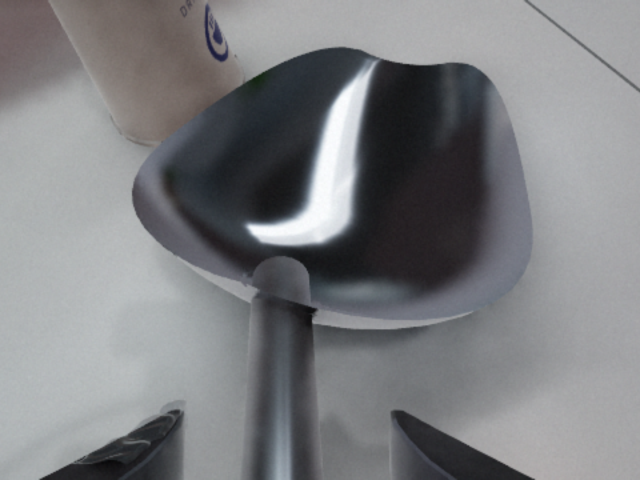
Out of the spot at (x=278, y=300) and the metal scoop at (x=307, y=232), which is closer in? Should be the spot at (x=278, y=300).
Out of the spot at (x=411, y=279) and the spot at (x=11, y=140), which is closer in? Should be the spot at (x=411, y=279).
Out of the spot at (x=268, y=74) and the spot at (x=307, y=452), which is closer in? Should be the spot at (x=307, y=452).
